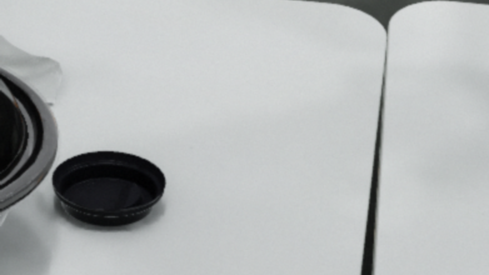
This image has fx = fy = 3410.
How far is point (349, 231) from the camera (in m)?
2.497
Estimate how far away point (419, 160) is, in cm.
259.8
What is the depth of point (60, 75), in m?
2.638
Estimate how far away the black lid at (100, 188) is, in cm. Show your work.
True size: about 7.9 cm
Endpoints: (54, 188), (163, 188)
Size in the image = 163 - 54 = 109 px
Distance = focal length * true size / size in the image = 3410 * 7.9 / 109 = 247.1 cm
